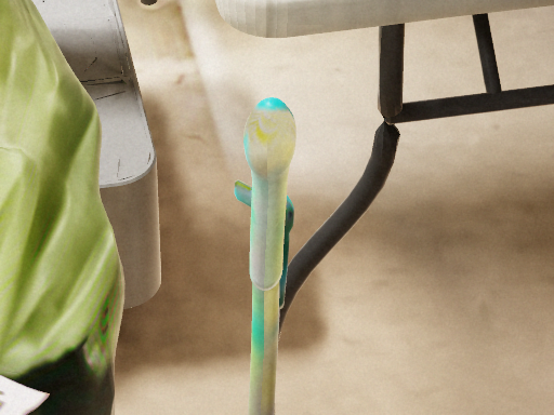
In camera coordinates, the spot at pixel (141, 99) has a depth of 2.30 m.
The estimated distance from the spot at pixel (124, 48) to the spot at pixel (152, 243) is 0.25 m.
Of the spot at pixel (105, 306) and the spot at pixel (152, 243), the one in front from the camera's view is the spot at pixel (105, 306).
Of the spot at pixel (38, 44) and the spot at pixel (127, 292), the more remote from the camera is the spot at pixel (127, 292).
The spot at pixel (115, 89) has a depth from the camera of 2.31 m.
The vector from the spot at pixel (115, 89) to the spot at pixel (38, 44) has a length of 0.76 m.
